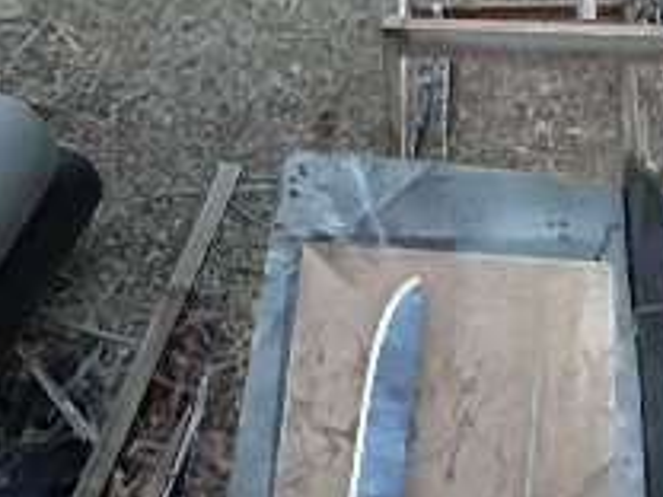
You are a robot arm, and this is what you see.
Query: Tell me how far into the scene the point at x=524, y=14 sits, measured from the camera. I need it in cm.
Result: Along the camera's viewing axis, the point at x=524, y=14 is 80.9 cm out.
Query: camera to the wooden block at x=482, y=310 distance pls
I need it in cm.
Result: Looking through the camera, the wooden block at x=482, y=310 is about 50.2 cm away.
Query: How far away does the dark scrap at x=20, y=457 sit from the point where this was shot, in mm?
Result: Looking through the camera, the dark scrap at x=20, y=457 is about 691 mm away.
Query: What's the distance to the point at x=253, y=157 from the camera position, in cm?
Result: In camera coordinates, the point at x=253, y=157 has a depth of 80.4 cm.
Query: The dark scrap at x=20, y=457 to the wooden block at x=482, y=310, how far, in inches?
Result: The dark scrap at x=20, y=457 and the wooden block at x=482, y=310 sit about 15.7 in from each other.
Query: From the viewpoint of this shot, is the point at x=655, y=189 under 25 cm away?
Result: No.
